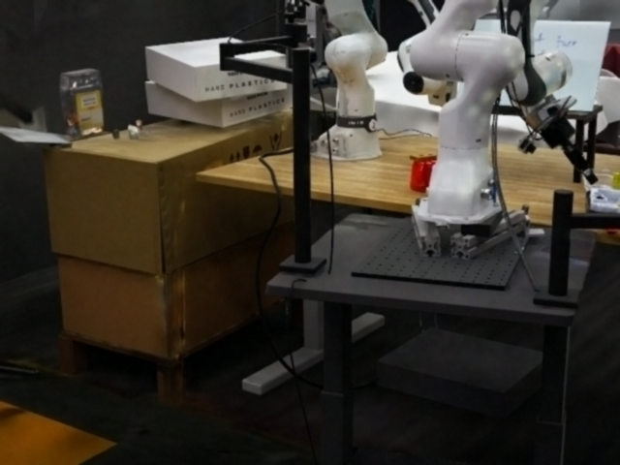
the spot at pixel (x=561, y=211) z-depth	1.86 m
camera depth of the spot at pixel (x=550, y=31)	3.01 m
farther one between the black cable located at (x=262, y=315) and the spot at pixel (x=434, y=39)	The black cable located at (x=262, y=315)
